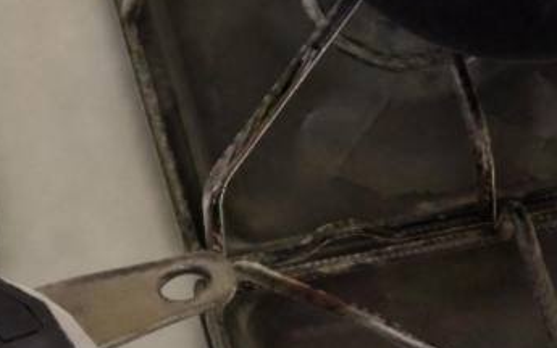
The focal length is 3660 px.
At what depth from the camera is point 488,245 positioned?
1.31 metres

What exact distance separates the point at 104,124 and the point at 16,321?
49.2cm

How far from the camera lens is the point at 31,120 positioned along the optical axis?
1.33 m

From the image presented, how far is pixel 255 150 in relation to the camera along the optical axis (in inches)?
52.96

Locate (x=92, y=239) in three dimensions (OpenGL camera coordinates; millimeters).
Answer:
(-66, -23, -1302)

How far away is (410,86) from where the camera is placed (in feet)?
4.46

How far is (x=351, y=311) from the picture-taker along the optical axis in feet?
4.09

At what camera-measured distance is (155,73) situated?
1339 mm

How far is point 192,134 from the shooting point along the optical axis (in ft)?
4.38

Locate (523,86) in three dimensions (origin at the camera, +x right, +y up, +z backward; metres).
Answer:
(0.091, 0.033, -1.365)

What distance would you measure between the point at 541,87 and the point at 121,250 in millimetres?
177

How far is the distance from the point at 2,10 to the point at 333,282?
0.17m

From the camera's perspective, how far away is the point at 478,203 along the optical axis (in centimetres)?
130.0

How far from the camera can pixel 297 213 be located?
1.33m

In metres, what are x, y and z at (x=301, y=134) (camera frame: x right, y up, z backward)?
(0.008, 0.015, -1.350)
